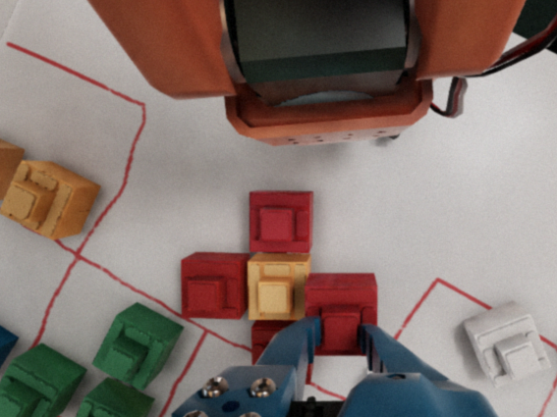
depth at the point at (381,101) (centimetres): 8.3
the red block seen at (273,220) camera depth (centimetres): 17.8
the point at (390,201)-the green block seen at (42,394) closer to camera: point at (390,201)
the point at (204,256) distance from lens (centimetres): 20.8
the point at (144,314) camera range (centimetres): 22.3
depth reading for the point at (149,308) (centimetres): 23.1
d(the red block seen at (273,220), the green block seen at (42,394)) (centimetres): 16.6
